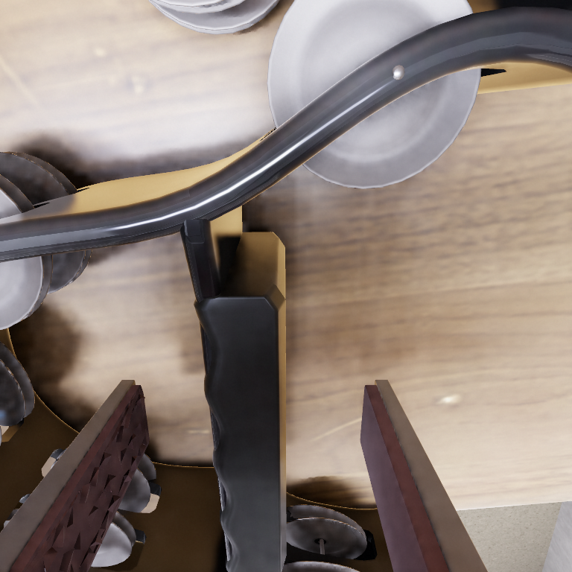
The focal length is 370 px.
Please tell me the depth of point 292,52 as seen from the camera.
A: 6.4 cm
B: 3.7 cm
Answer:
A
Distance from camera to point 342,388: does it exceed 30 cm?
A: No
B: Yes
Answer:
A
What distance separates point 482,485 from the camera?
A: 99.0 cm
B: 28.3 cm
C: 15.2 cm
D: 53.0 cm
Answer:
C
